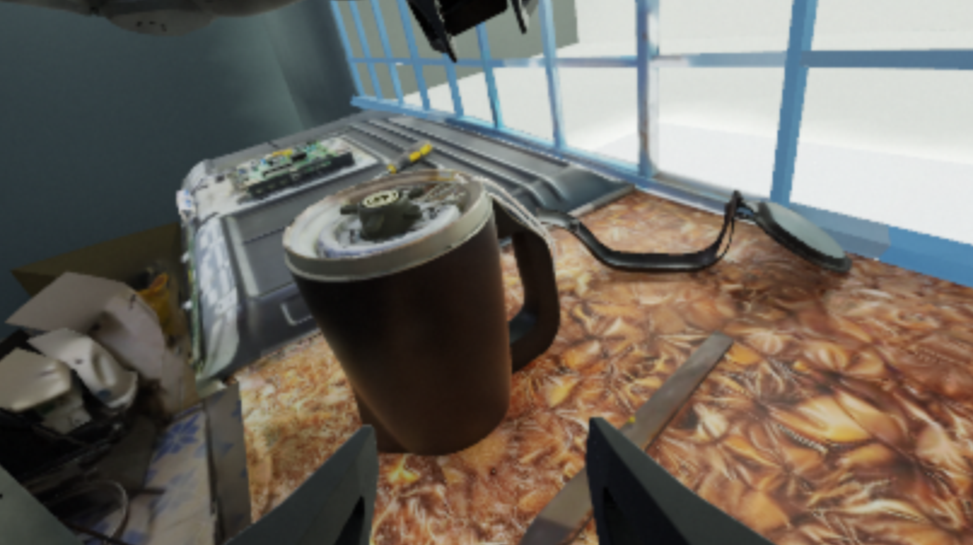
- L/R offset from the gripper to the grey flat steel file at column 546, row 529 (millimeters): 45 right
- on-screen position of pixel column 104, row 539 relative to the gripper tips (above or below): below
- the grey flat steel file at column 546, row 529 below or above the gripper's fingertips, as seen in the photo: below
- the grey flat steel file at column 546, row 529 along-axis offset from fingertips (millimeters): 128
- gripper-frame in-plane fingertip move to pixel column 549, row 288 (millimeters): 68 right, 115 down
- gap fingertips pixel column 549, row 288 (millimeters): 337
